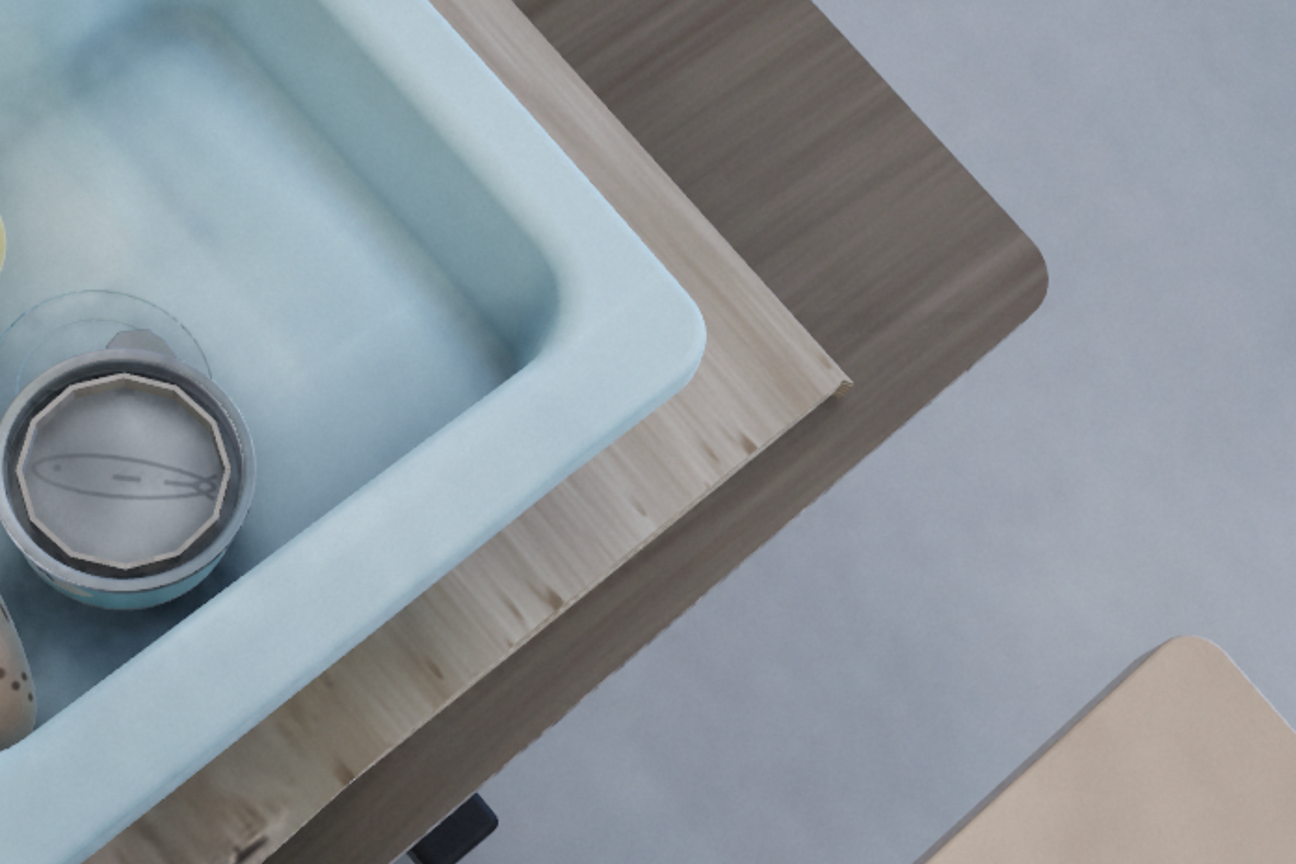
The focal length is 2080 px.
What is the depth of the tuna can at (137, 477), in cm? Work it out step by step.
Actual size: about 5.2 cm
Opposite edges: (22, 449), (223, 499)
Size in pixels = sqrt((223 - 22)^2 + (499 - 449)^2) = 207 px
Depth = focal length * actual size / size in pixels = 2080 * 5.2 / 207 = 52.3 cm
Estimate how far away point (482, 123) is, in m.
0.556
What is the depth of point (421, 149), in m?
0.568
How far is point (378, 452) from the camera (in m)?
0.578
